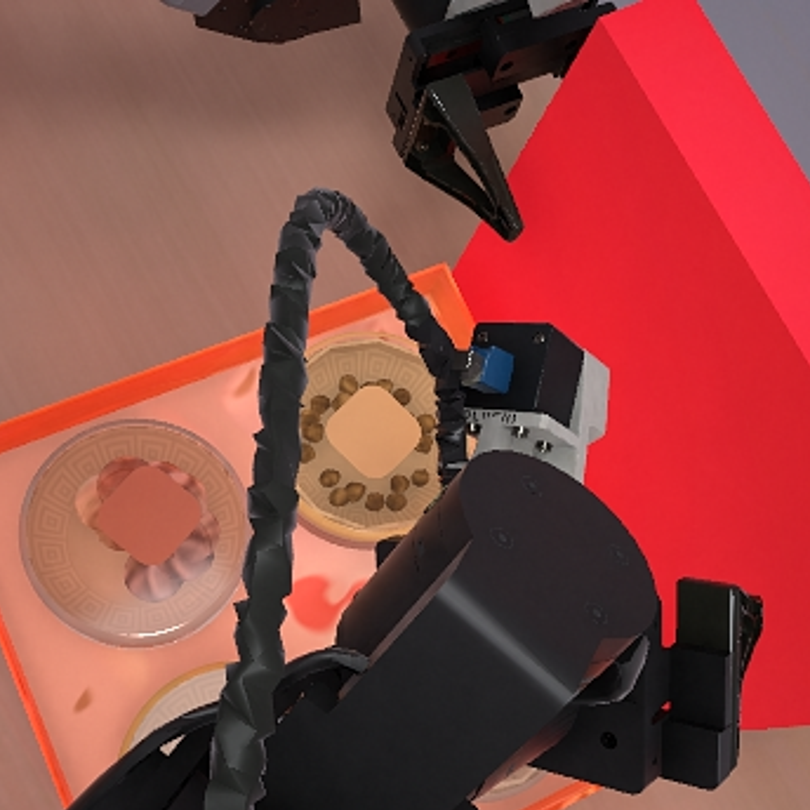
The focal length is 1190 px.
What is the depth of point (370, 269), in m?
0.340
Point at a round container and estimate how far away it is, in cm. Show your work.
Position in the image: (163, 561)
Edge pixels: (135, 419), (135, 644)
Size in the image = 644 - 419 = 225 px
Actual size ~ 11.2 cm
Depth = focal length * actual size / size in the image = 1190 * 11.2 / 225 = 59.2 cm
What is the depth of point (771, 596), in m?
0.523
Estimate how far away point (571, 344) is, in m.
0.382
